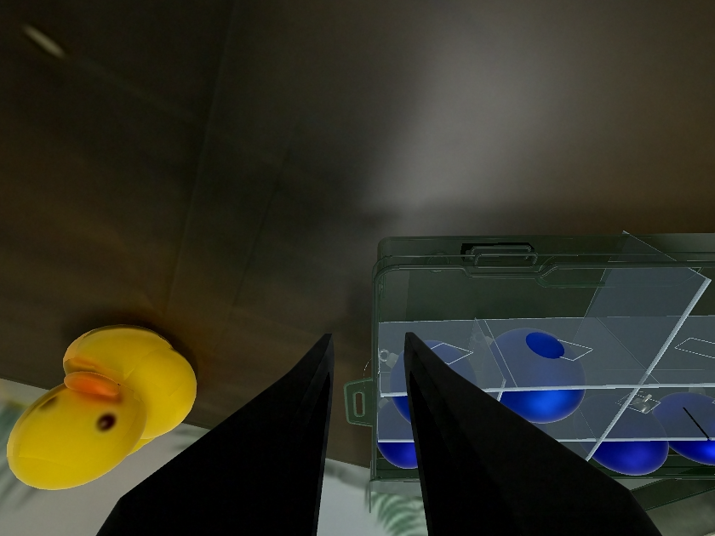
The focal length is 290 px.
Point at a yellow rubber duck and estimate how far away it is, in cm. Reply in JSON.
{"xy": [88, 413], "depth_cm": 15.4}
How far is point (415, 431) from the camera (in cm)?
9.4
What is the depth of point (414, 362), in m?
0.09
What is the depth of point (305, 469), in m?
0.09
